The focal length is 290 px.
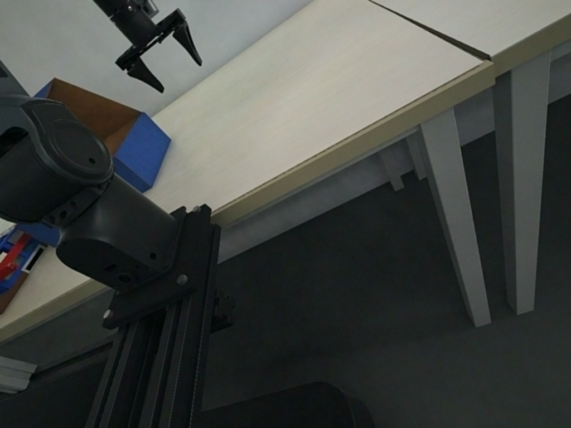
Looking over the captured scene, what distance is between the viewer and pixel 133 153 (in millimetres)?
551

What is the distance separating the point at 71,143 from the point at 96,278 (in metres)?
0.13

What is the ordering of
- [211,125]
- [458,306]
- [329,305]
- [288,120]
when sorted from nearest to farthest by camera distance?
[288,120] → [211,125] → [458,306] → [329,305]

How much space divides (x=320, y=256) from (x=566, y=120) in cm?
100.0

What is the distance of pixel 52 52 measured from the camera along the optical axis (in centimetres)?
82.9

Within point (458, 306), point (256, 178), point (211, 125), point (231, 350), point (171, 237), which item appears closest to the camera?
point (171, 237)

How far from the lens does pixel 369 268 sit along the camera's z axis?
3.490 feet

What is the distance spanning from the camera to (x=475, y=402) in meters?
0.70

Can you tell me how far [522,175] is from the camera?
42.6 centimetres

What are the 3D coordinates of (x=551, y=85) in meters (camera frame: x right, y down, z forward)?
(0.959, -0.464, 1.049)

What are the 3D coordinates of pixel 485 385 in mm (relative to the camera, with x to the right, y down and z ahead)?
(489, 418, 710)

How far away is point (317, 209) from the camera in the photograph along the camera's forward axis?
134.7 cm

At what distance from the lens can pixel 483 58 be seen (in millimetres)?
293

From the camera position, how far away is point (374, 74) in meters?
0.38

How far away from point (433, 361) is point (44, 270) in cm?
96.2

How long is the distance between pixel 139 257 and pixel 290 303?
945 mm

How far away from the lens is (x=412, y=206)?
1133 millimetres

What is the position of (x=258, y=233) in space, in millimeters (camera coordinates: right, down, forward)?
(-132, 94, 1416)

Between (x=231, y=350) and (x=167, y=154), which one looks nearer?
(x=167, y=154)

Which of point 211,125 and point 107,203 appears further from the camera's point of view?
point 211,125

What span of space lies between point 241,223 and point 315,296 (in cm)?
48.7

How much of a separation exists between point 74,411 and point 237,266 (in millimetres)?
1153

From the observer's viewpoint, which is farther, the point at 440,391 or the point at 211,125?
the point at 440,391
